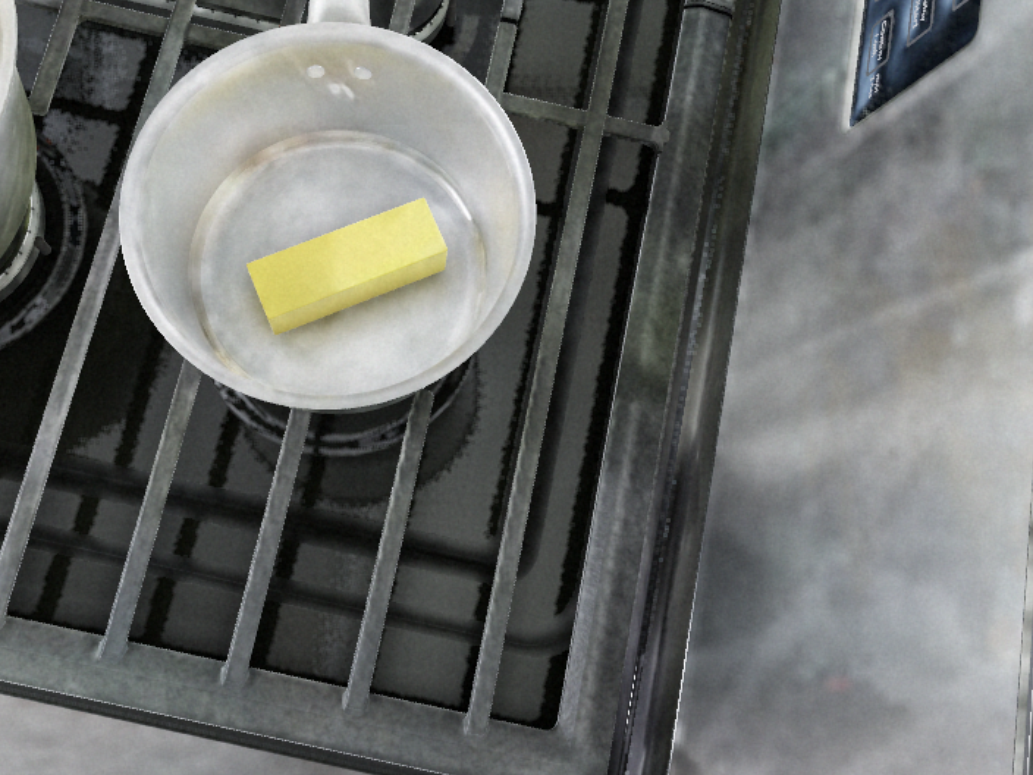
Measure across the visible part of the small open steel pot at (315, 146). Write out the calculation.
True size ~ 15.2 cm
Edge pixels: (198, 64), (519, 289)
Size in the image = sqrt((519 - 198)**2 + (289 - 64)**2) = 392 px
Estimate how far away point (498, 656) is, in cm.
45.2
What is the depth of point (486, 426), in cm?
53.9
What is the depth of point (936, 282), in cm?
28.6
